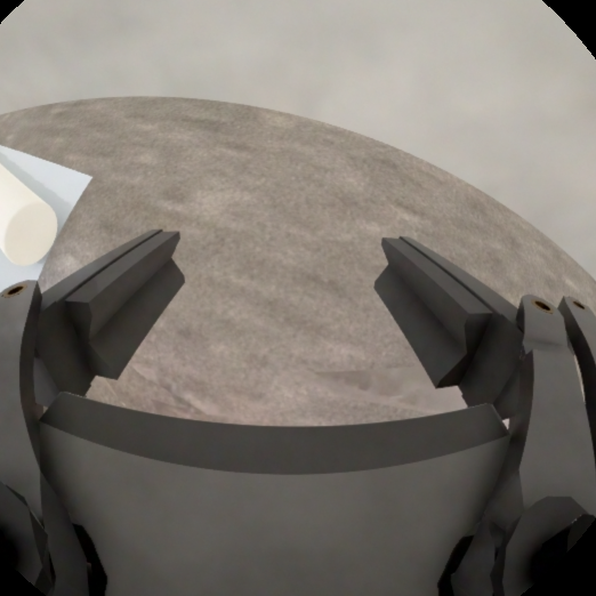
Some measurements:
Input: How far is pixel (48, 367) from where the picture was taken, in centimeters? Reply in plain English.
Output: Seen from the camera, pixel (48, 367) lies at a depth of 3.5 centimetres.
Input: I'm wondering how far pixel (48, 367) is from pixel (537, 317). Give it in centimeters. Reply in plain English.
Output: Pixel (537, 317) and pixel (48, 367) are 9.1 centimetres apart.
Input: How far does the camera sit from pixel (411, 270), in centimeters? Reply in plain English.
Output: The camera is separated from pixel (411, 270) by 7.2 centimetres.
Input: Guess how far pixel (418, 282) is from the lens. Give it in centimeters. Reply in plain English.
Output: From the viewpoint of this photo, pixel (418, 282) is 7.0 centimetres away.
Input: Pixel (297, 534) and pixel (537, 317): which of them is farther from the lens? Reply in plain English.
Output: Of the two, pixel (297, 534) and pixel (537, 317), the farther is pixel (537, 317).
